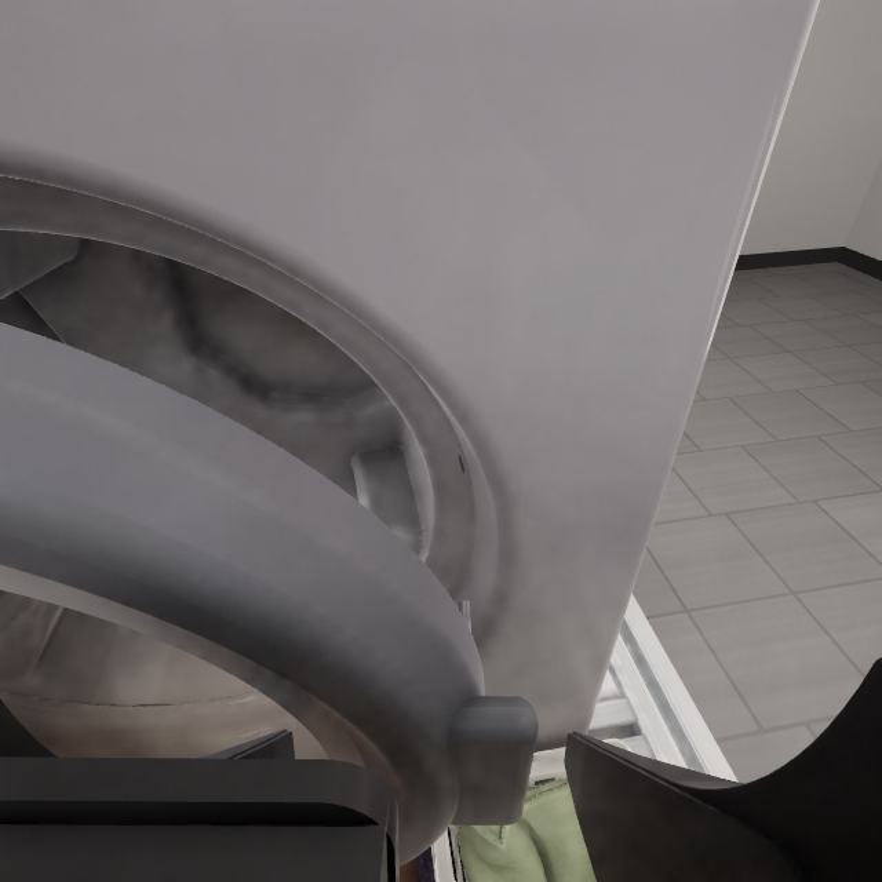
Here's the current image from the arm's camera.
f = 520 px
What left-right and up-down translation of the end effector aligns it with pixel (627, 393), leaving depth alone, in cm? Shift 5.3 centimeters to the right and 9.1 centimeters up.
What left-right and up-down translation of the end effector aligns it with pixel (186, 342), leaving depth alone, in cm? Shift 10.5 centimeters to the left and 9.0 centimeters up.
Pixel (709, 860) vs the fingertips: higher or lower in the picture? In the picture, pixel (709, 860) appears lower than the fingertips.
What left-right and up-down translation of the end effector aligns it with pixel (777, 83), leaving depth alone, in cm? Shift 6.8 centimeters to the right and 15.8 centimeters up.
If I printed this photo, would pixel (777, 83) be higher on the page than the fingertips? Yes.
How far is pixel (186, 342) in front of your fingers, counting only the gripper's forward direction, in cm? Around 11.9 centimeters to go.
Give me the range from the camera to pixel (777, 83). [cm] Around 10.1 centimeters.
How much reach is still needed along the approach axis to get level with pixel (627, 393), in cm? 3.0 centimeters more.
